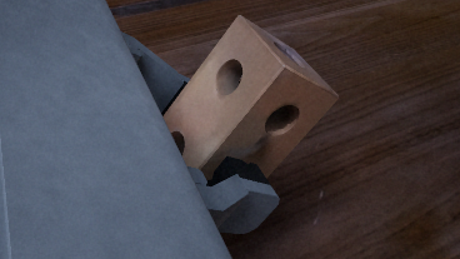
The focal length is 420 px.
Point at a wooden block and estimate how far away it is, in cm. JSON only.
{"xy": [271, 90], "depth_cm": 11.6}
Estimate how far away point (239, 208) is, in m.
0.12
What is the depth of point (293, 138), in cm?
13.6
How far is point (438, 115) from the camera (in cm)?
28.9
